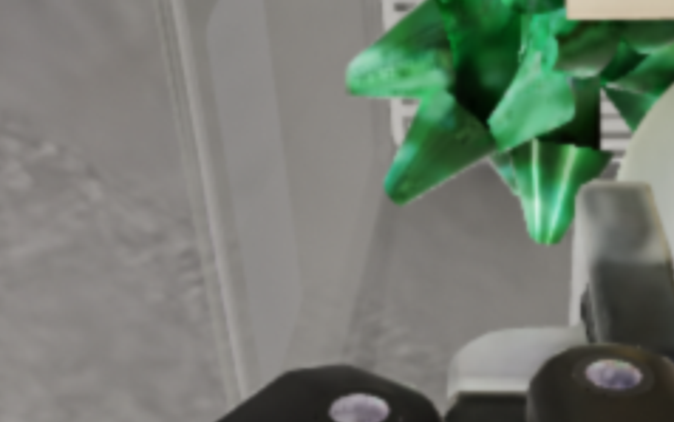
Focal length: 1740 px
Q1. I'm trying to tell which is farther from the camera, the spot at (80, 298) or the spot at (661, 1).
1. the spot at (80, 298)
2. the spot at (661, 1)
A1. 1. the spot at (80, 298)

Q2. I'm trying to tell which is farther from the camera, the spot at (151, 346) or the spot at (502, 60).
1. the spot at (151, 346)
2. the spot at (502, 60)
A2. 1. the spot at (151, 346)

Q3. I'm trying to tell which is farther from the camera, the spot at (80, 403) or the spot at (171, 128).
1. the spot at (171, 128)
2. the spot at (80, 403)
A3. 2. the spot at (80, 403)

Q4. Report the depth value at the spot at (511, 43).
1. 100.3 cm
2. 22.6 cm
3. 211.6 cm
4. 47.6 cm
A4. 2. 22.6 cm

Q5. Let me check the distance from the spot at (511, 43) to the spot at (171, 128).
1. 10.8 cm
2. 39.5 cm
3. 20.6 cm
4. 5.6 cm
A5. 4. 5.6 cm

